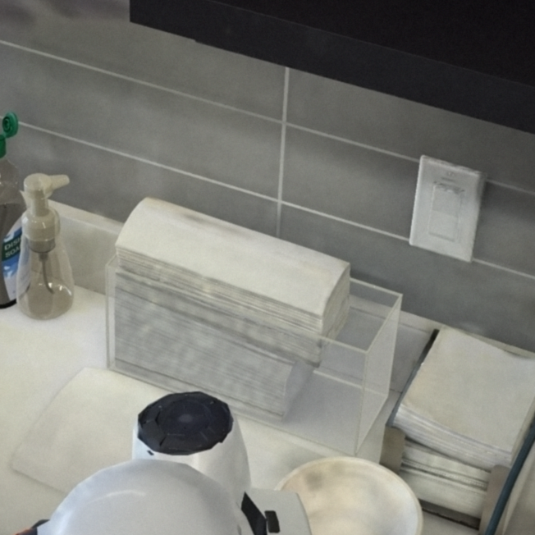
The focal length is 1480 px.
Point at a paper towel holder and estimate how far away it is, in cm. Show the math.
Pixel: (258, 374)
Opposite edges: (105, 287), (390, 379)
Apparent size = √((390 - 105)² + (379 - 287)²) = 299 px
Real size ≈ 32.6 cm
Distance from the camera = focal length · real size / apparent size = 1480 · 32.6 / 299 = 161.4 cm
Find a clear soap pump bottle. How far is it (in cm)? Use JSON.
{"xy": [52, 287], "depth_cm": 170.8}
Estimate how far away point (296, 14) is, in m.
1.068
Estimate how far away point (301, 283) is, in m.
1.522
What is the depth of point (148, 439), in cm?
103.0
